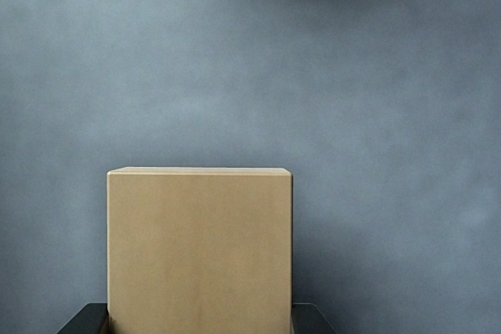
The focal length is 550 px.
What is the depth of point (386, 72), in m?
0.116
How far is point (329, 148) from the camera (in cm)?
11.6
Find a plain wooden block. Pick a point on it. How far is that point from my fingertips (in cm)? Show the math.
Where the fingertips would meet: at (195, 325), depth ≈ 9.3 cm
Plain wooden block: at (179, 294), depth ≈ 8.6 cm
Forward = object depth − fingertip depth = 8.6 − 9.3 = -0.7 cm
Right of the fingertips ≈ -0.2 cm
Down from the fingertips ≈ -0.7 cm
Distance = √(forward² + right² + down²) = √((-0.7)² + (-0.2)² + (-0.7)²) = 1.0 cm
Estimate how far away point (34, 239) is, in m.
0.117
